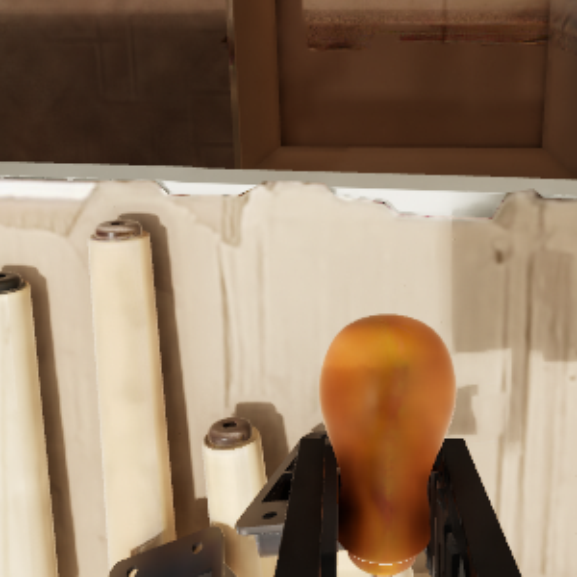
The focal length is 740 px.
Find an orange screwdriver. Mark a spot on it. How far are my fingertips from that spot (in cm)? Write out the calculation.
Where the fingertips would meet: at (381, 492), depth ≈ 18.7 cm
Orange screwdriver: at (364, 389), depth ≈ 15.2 cm
Forward = object depth - fingertip depth = 15.2 - 18.7 = -3.5 cm
Right of the fingertips ≈ -0.5 cm
Down from the fingertips ≈ -3.4 cm
Straight-line distance = √(forward² + right² + down²) = √((-3.5)² + (-0.5)² + (-3.4)²) = 4.9 cm
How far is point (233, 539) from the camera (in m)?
0.292
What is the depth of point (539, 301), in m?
0.279
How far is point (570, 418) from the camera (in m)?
0.289
